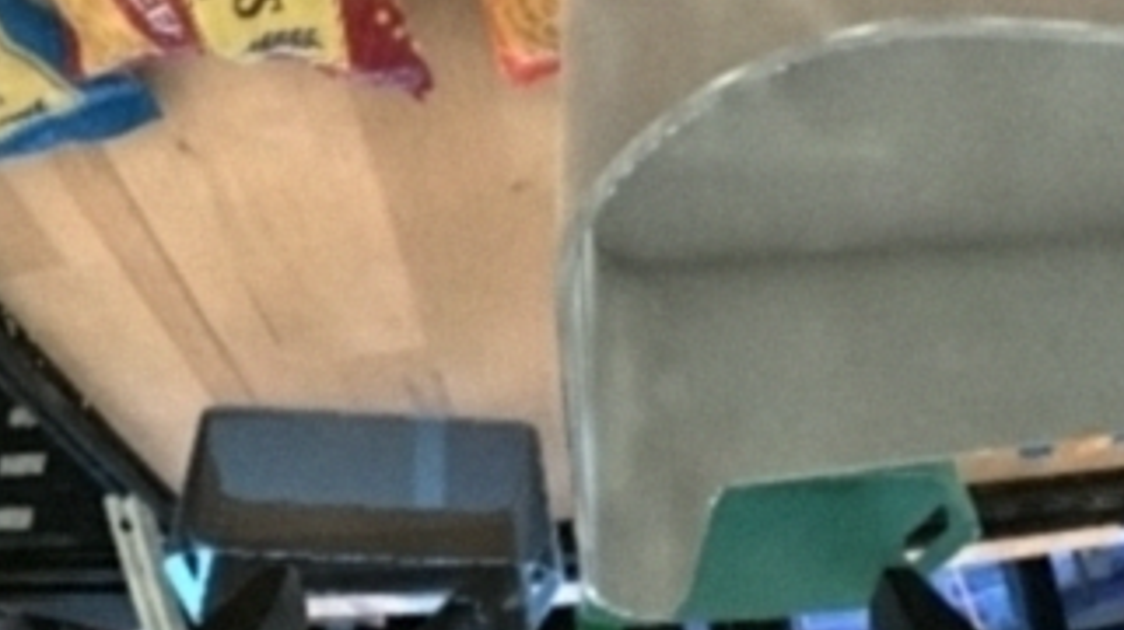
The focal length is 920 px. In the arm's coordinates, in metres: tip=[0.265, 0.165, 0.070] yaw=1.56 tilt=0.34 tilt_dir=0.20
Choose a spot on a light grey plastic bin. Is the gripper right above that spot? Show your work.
Light grey plastic bin: at (817, 96)
Going straight down, the gripper lands at: (581, 511)
Gap right in the image ≈ 0.051 m
Gap up in the image ≈ 0.000 m
Image right, in the arm's axes = (cos(yaw), sin(yaw)) = (cos(1.56), sin(1.56)) = (0.011, 1.000)
Image up, in the arm's axes = (-sin(yaw), cos(yaw)) = (-1.000, 0.011)
Move = gap right * image right + gap up * image up = 0.051 * (0.011, 1.000) + 0.000 * (-1.000, 0.011) = (0.001, 0.051) m
Target = tip + move = (0.265, 0.165) + (0.001, 0.051) = (0.266, 0.216) m
Distance to move = sqrt(0.001^2 + 0.051^2) = 0.051 m
Lined up (within 0.02 m)? 0.051 >= 0.02, so no
